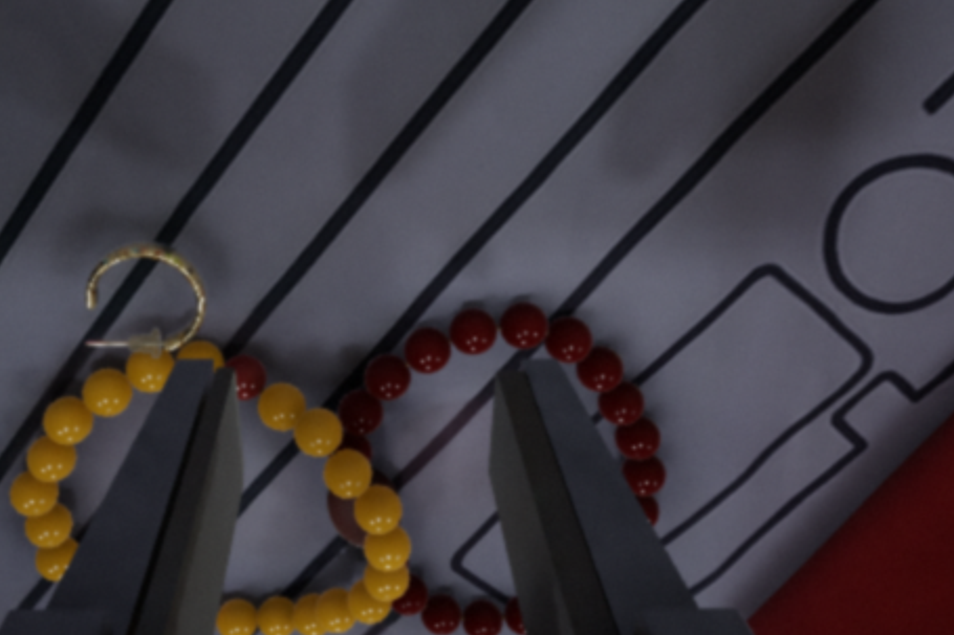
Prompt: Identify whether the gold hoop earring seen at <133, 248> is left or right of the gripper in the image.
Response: Left

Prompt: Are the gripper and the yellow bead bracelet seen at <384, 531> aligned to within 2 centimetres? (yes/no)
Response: No

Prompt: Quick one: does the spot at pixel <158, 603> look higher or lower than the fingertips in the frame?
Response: Lower

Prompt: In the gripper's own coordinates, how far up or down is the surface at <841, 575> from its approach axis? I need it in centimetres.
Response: Down 5 centimetres

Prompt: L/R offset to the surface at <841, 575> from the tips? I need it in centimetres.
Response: Right 8 centimetres

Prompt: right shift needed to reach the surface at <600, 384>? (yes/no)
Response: Yes

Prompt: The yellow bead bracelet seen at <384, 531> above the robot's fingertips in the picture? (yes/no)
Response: No

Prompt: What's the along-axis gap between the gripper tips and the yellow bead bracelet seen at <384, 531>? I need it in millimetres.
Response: 23 millimetres

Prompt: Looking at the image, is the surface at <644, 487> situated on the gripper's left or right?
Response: Right

